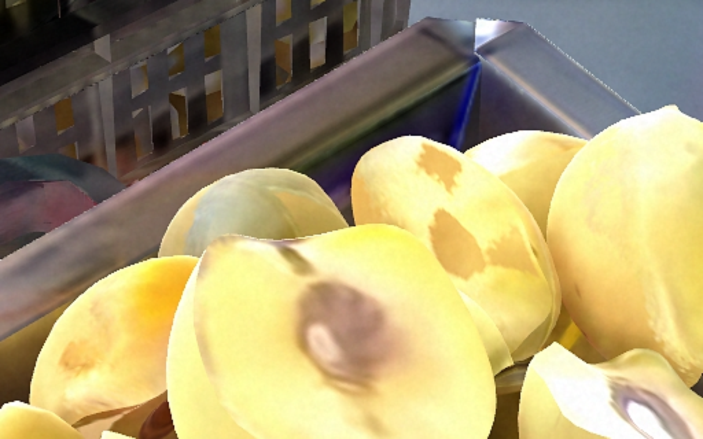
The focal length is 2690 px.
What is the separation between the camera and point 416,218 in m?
0.678

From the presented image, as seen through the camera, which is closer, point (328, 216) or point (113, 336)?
point (113, 336)

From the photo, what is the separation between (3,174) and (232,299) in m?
0.416

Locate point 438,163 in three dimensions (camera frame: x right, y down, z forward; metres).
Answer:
(0.022, -0.014, 0.675)

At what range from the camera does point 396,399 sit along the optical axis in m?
0.565

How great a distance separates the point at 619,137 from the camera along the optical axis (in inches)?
26.39

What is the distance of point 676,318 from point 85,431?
145 mm

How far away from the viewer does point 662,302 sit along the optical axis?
647 mm

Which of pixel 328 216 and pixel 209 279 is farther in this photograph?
pixel 328 216

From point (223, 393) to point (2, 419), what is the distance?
8.9cm

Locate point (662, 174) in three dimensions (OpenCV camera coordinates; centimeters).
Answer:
(7.6, -1.1, 65.5)

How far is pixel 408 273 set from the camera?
58.8 centimetres

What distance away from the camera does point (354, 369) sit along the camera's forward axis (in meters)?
0.570

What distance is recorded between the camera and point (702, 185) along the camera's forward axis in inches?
25.77

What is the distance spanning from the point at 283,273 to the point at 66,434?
81 mm

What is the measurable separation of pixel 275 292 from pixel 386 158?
4.68 inches

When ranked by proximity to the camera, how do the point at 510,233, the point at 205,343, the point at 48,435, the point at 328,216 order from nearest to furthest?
the point at 205,343 < the point at 48,435 < the point at 510,233 < the point at 328,216

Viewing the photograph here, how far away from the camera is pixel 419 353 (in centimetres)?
57.6

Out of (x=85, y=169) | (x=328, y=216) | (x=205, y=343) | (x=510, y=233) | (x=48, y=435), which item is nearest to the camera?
(x=205, y=343)

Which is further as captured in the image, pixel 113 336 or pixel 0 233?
pixel 0 233

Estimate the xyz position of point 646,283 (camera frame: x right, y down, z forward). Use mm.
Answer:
(71, 15, 648)

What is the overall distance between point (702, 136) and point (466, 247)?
0.065m

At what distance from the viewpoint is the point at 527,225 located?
2.177ft
